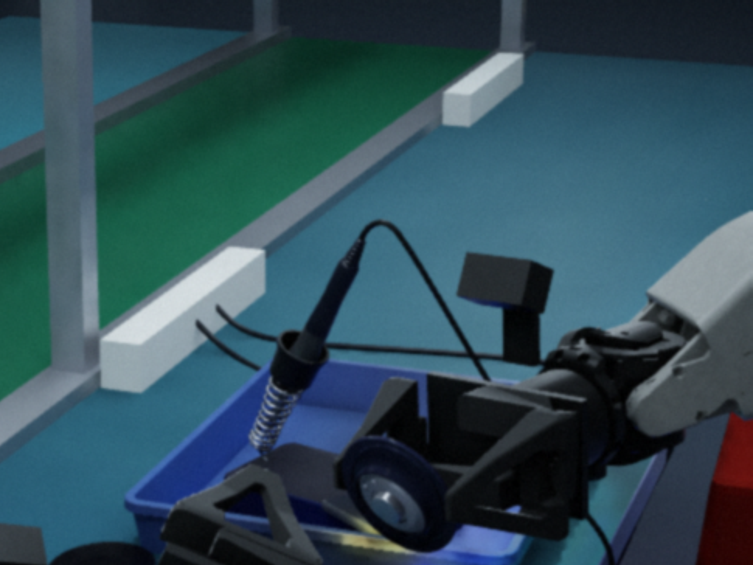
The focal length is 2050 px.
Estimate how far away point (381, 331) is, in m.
1.841
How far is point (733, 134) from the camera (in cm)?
260.2
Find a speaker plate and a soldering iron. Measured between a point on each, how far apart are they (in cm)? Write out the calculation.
Speaker plate: pixel (390, 469), depth ≈ 102.2 cm
Soldering iron: pixel (339, 278), depth ≈ 137.2 cm
Offset in the image plane ≈ 11.2 cm
Depth offset = 137.2 - 102.2 = 35.0 cm
Total distance = sqrt(offset in the image plane^2 + depth offset^2) = sqrt(11.2^2 + 35.0^2) = 36.7 cm
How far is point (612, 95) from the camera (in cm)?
282.8
